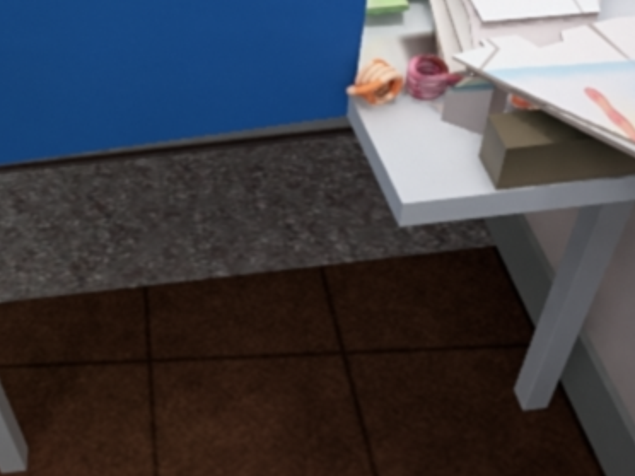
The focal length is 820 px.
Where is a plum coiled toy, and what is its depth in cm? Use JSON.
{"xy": [431, 81], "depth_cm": 66.5}
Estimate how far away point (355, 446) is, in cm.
115.5
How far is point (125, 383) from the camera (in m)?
1.253
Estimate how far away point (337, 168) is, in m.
1.567
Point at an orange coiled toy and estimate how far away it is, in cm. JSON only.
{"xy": [381, 74], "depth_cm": 66.3}
